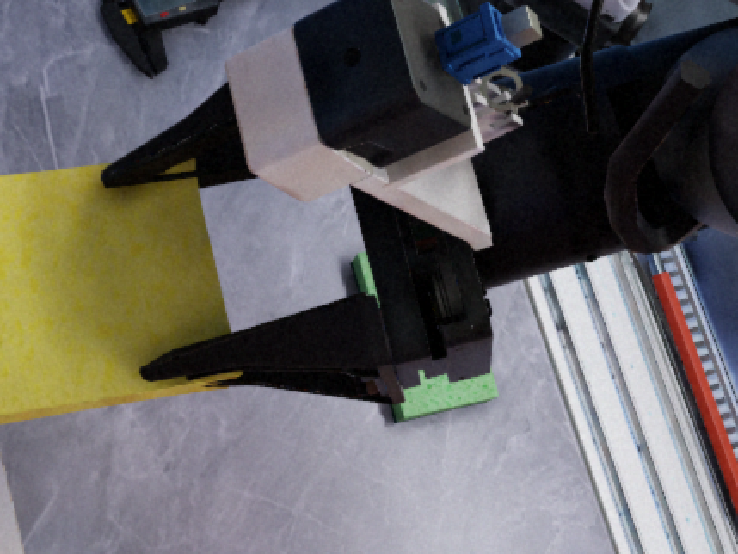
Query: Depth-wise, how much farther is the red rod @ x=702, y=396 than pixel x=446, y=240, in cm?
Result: 55.8
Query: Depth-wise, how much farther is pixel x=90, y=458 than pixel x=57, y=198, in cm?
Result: 39.7
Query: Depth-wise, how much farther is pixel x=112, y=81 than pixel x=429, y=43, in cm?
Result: 58.3
